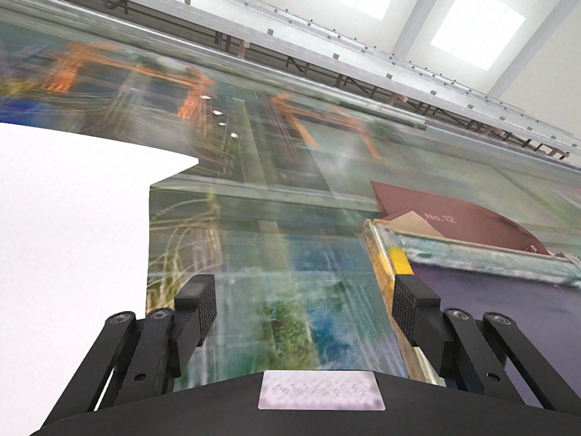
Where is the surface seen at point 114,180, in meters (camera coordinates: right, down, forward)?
(-0.226, -0.048, 0.329)

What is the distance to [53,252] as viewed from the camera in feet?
0.78

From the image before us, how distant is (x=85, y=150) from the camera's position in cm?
35.2

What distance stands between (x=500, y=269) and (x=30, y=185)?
61.7cm

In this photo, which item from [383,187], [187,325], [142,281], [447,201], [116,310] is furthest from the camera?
[447,201]

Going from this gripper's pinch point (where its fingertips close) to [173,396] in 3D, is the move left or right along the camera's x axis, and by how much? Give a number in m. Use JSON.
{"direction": "left", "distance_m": 0.025}

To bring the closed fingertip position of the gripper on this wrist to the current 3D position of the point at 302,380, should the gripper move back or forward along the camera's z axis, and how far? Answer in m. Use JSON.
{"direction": "back", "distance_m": 0.053}

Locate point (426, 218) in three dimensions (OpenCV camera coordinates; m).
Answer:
(0.284, 0.002, 0.532)

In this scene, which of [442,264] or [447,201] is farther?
[447,201]

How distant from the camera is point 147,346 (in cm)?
6.0

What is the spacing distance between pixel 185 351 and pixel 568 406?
8.4 centimetres

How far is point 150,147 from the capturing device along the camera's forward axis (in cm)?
40.3

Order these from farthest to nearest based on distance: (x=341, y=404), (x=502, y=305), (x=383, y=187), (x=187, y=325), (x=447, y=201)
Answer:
(x=447, y=201) → (x=383, y=187) → (x=502, y=305) → (x=187, y=325) → (x=341, y=404)

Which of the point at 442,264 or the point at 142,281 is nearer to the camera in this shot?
the point at 142,281

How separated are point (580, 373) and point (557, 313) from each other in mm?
91

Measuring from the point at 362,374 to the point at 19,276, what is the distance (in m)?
0.29

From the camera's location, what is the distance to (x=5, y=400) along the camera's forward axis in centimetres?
16.3

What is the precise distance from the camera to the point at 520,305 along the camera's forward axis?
35.5 centimetres

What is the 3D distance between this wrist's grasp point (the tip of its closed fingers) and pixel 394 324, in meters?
0.23

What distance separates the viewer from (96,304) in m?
0.22

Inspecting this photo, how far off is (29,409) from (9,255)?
0.442ft

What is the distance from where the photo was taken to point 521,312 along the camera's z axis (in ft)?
1.13

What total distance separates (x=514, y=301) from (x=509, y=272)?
0.05m

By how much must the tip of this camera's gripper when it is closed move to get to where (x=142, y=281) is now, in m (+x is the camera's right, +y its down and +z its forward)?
(-0.147, 0.031, 0.145)

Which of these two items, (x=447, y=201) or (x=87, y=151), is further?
(x=447, y=201)

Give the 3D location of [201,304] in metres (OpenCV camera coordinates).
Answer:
(-0.029, 0.028, 0.084)

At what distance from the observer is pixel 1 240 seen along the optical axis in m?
0.23
